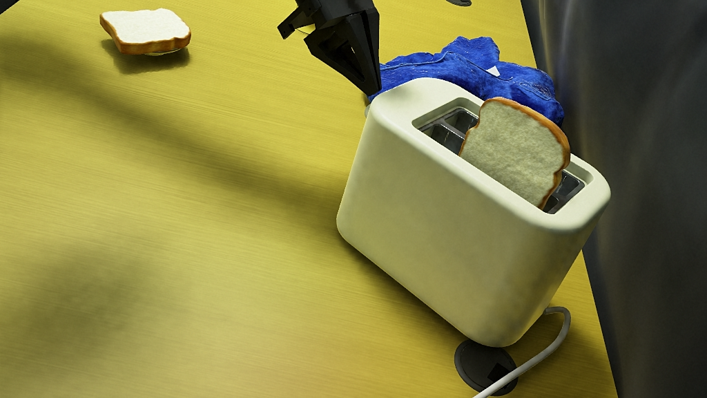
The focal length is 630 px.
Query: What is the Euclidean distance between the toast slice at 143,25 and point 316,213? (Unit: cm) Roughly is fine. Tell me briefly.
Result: roughly 37cm
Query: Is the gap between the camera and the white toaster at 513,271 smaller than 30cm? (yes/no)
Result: no
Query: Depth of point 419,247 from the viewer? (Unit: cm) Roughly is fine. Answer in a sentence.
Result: It's about 59cm away.
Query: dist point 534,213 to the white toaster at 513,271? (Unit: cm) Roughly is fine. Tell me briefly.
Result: roughly 6cm
